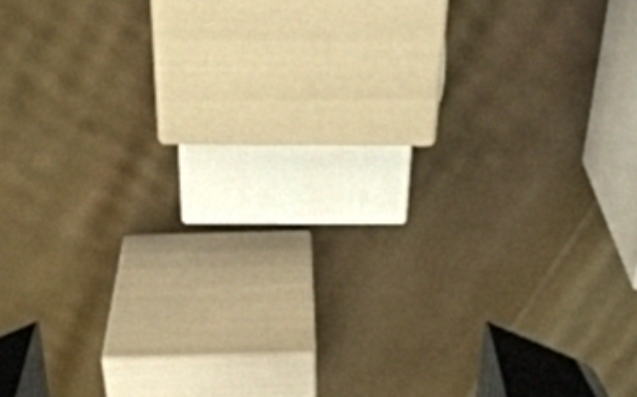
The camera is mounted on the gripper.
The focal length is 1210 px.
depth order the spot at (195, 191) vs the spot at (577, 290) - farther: spot at (577, 290)
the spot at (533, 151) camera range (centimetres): 17.5
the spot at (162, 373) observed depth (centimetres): 15.9
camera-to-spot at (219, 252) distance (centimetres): 17.6
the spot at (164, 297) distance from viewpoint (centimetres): 16.8
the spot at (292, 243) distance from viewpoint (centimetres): 17.8
